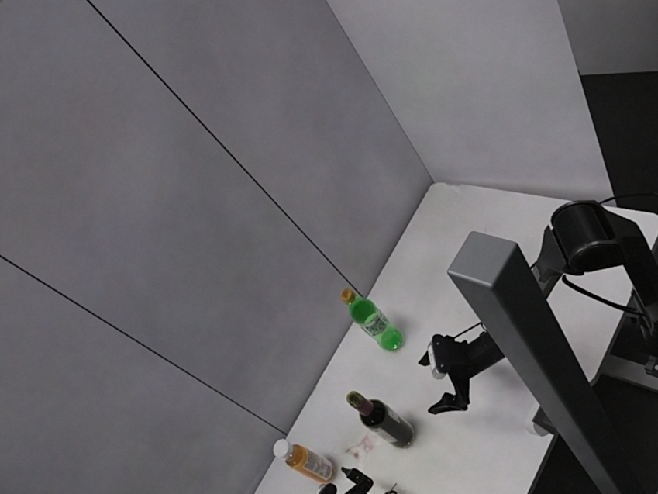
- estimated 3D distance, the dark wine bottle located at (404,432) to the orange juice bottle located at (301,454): 0.22 meters.
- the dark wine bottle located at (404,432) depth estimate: 1.28 meters.
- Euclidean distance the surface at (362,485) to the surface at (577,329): 0.55 meters.
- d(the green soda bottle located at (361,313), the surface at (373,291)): 0.27 meters.
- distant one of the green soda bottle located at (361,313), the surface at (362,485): The green soda bottle located at (361,313).
